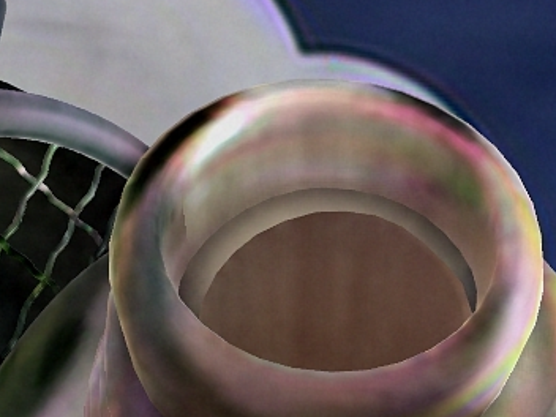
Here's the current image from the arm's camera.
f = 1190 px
line length the surface at x=315, y=32 to the surface at x=223, y=41: 3 centimetres.
line length the surface at x=504, y=108 to the surface at x=220, y=136: 25 centimetres.
line length the surface at x=319, y=281 to the surface at x=220, y=207: 2 centimetres.
the surface at x=504, y=108 range from camera: 35 centimetres.
